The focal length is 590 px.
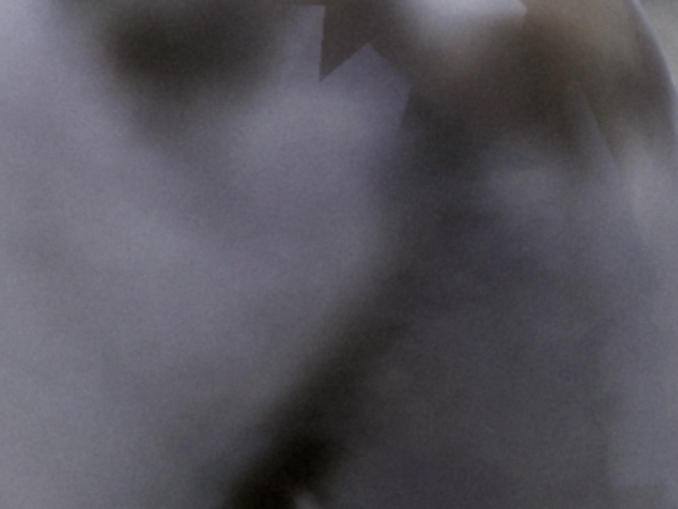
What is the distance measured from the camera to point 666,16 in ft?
0.338

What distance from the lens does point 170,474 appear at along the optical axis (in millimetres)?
38

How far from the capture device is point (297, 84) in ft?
0.081

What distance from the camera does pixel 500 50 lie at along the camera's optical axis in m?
0.028

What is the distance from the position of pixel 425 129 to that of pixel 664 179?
13 millimetres

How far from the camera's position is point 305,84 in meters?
0.025

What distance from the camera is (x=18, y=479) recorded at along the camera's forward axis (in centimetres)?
4.2

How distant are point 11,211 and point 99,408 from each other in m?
0.014

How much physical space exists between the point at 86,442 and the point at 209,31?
2.8 cm

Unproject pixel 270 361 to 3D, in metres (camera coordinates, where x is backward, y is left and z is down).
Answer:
(-0.031, 0.004, 0.006)

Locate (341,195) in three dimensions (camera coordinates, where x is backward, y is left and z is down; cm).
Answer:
(-2.7, 0.0, -0.3)

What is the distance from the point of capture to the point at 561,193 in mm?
29

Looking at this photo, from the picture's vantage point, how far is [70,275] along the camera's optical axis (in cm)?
2.9

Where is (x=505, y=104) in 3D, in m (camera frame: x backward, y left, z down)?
(-0.029, -0.007, -0.007)

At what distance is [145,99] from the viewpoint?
2.5cm

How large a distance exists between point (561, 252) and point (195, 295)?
1.8cm
